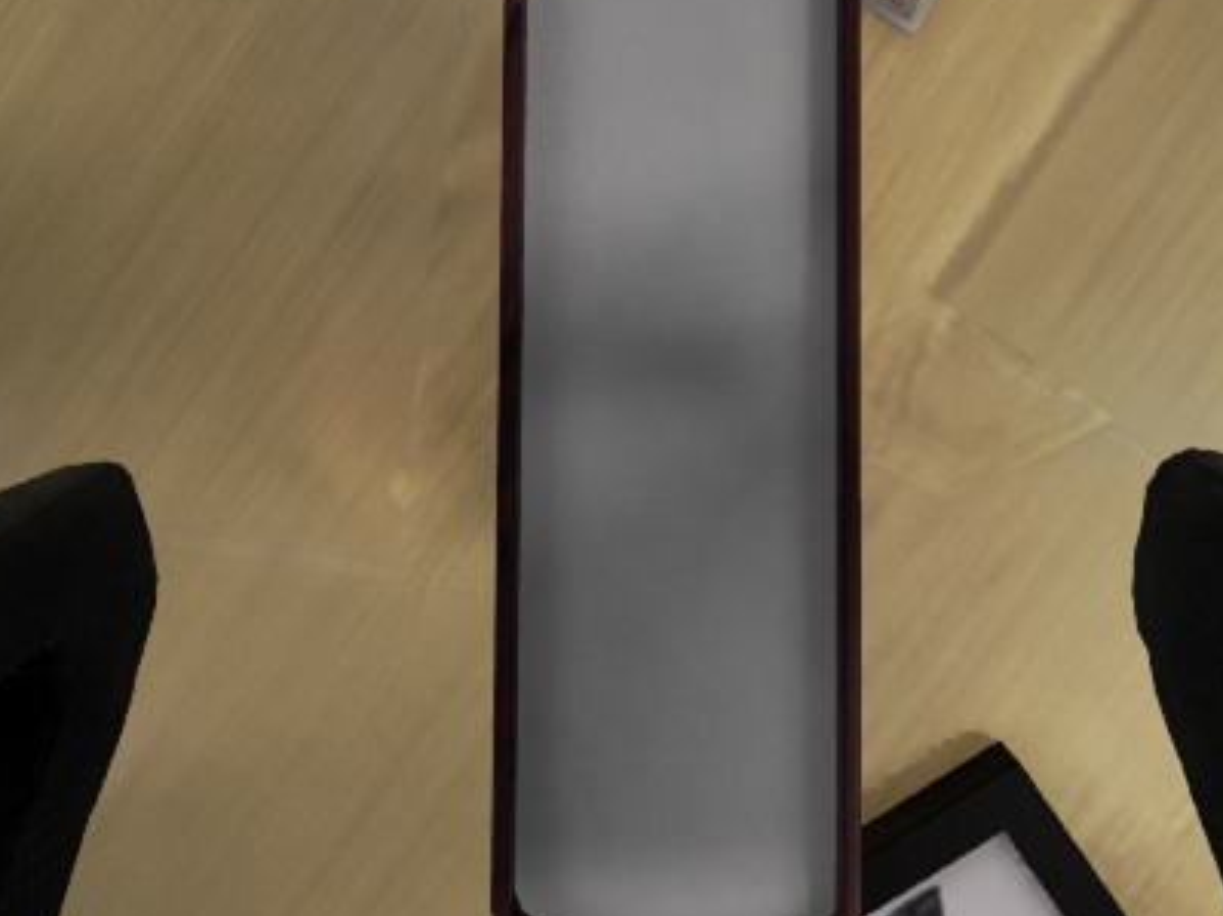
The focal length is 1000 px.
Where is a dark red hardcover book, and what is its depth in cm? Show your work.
Location: (608, 752)
Edges: (499, 306), (860, 306)
Size in the image = 860 - 499 = 361 px
Physical size ~ 4.1 cm
Distance = focal length * physical size / size in the image = 1000 * 4.1 / 361 = 11.4 cm
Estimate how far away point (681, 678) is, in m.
0.118
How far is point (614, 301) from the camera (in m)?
0.121
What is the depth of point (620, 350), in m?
0.120
